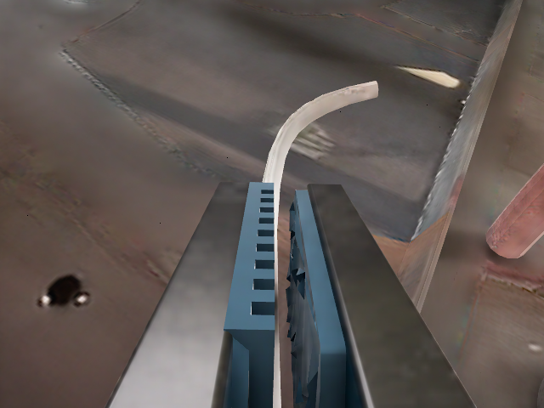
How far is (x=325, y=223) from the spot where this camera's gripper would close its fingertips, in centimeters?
2.1

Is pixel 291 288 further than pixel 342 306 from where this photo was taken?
Yes

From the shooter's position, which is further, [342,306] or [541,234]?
[541,234]

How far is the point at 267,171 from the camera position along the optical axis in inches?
3.95

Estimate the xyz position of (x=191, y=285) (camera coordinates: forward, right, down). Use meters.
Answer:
(0.040, -0.007, 0.008)

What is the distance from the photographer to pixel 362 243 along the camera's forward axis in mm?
50

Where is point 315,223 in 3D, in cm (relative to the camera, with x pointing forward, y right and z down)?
(5.7, 0.6, 0.3)

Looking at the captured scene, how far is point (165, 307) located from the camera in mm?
37

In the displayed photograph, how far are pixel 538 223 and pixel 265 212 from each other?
14.4cm

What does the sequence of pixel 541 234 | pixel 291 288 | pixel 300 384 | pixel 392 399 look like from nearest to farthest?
pixel 392 399 < pixel 300 384 < pixel 291 288 < pixel 541 234

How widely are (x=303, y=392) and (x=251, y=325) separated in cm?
1.2

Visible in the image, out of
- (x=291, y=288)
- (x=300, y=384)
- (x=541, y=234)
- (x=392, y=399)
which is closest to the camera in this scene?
(x=392, y=399)

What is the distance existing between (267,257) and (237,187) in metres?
0.025

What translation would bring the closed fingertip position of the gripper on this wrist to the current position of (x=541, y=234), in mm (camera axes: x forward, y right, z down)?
(93, 103, 4)

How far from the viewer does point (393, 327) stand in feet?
0.114

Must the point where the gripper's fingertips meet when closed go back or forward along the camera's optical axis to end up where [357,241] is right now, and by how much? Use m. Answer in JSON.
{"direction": "back", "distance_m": 0.025}

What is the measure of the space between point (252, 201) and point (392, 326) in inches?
1.27

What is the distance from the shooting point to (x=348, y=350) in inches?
1.29

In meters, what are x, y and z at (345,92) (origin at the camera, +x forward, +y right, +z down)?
(0.120, 0.020, -0.031)

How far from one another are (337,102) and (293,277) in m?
0.073

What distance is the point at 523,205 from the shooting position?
16.4 centimetres

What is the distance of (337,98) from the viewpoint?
12.0 centimetres

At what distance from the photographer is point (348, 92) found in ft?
0.394

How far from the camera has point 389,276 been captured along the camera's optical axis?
0.140 feet

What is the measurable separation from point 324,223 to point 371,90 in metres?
0.076

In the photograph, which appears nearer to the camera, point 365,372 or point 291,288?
point 365,372
